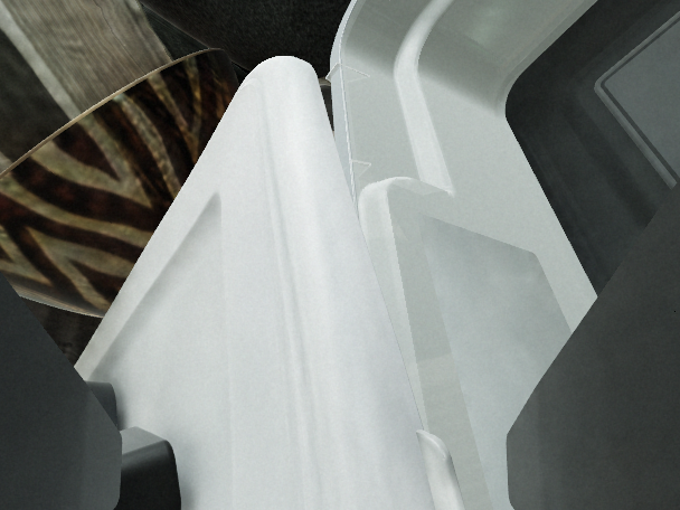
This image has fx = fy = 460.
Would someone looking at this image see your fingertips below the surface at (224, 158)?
yes

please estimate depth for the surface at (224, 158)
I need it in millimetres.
204

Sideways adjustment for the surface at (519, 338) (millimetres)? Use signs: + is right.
67

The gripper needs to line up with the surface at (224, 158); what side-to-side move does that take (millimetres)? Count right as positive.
-43

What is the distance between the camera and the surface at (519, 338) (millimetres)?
152

